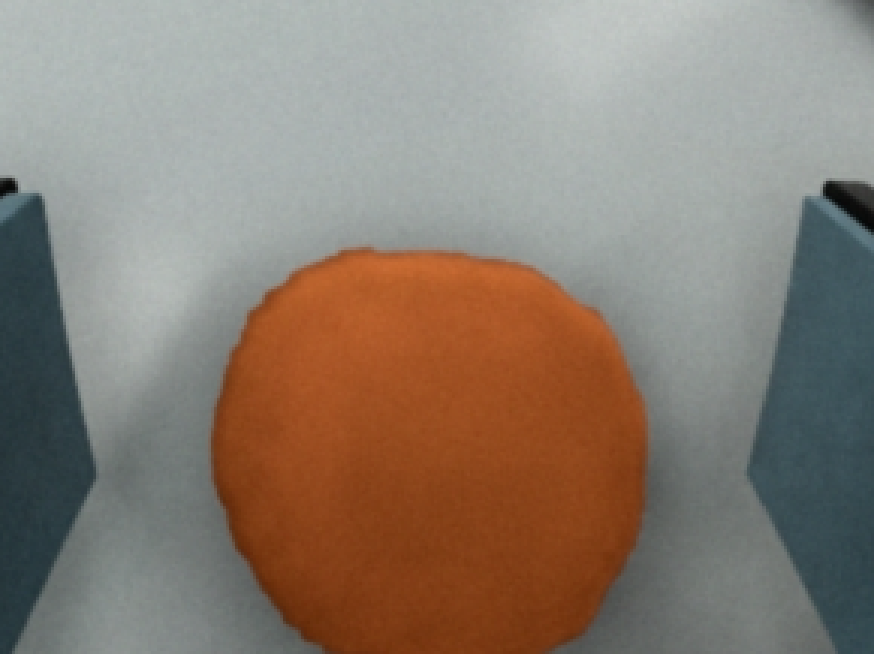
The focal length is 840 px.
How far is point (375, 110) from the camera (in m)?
0.093
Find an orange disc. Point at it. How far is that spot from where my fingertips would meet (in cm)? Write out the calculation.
Where the fingertips would meet: at (421, 347), depth ≈ 7.0 cm
Orange disc: at (435, 501), depth ≈ 7.9 cm
Ahead = object depth − fingertip depth = 7.9 − 7.0 = 0.9 cm
Right of the fingertips ≈ 0.1 cm
Down from the fingertips ≈ 1.5 cm
Total distance = √(ahead² + right² + down²) = √(0.9² + 0.1² + 1.5²) = 1.8 cm
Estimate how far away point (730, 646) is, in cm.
8.0
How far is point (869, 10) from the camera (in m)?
0.098
